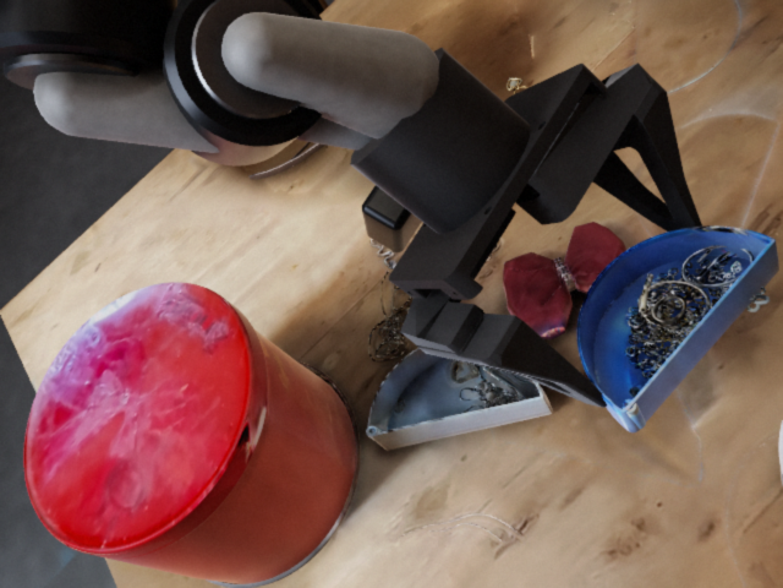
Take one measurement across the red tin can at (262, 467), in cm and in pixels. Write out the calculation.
True span ~ 14.1 cm
Edges: (170, 573), (336, 383)
Span in the image = sqrt((336 - 170)**2 + (573 - 383)**2) = 252 px
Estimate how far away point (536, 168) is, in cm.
28.5
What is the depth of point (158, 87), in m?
0.255
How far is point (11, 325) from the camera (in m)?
0.613
